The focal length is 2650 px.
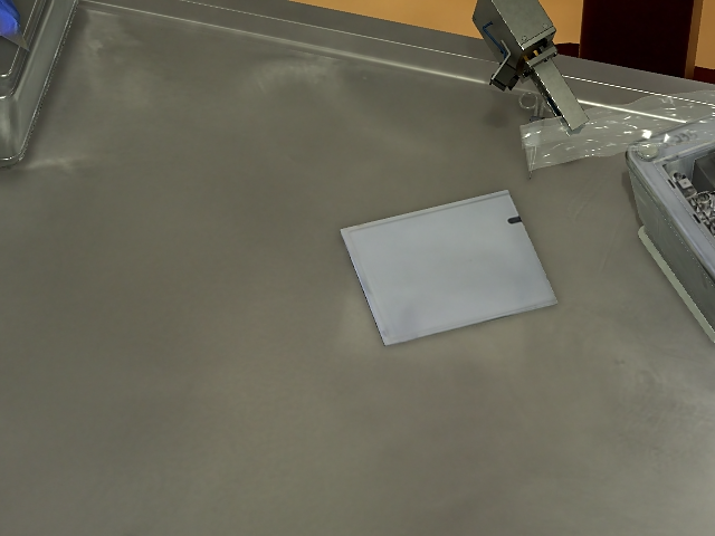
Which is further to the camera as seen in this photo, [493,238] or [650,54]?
[650,54]

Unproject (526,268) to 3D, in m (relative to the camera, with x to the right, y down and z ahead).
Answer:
(0.189, 0.001, 2.962)

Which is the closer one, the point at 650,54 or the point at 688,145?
the point at 688,145

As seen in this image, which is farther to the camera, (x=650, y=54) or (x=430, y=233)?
(x=650, y=54)

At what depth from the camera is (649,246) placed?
297.2 cm

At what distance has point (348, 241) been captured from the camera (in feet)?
9.78

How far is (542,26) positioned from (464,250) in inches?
11.46

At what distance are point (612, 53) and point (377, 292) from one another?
60.2 cm

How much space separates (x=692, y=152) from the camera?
2924 mm

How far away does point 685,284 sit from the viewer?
2940 mm

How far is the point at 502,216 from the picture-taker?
300.6 cm

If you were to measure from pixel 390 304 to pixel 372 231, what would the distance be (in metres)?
0.10

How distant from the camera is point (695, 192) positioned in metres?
2.90

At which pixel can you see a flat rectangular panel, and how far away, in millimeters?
[492, 267], 2962 millimeters

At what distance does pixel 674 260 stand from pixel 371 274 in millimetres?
335

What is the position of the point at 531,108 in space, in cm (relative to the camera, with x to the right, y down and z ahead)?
(20.5, -18.8, 312.5)

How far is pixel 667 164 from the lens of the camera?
9.568 ft

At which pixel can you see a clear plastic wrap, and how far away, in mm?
[657,120], 2879 mm

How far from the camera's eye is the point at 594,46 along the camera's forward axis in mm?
3364
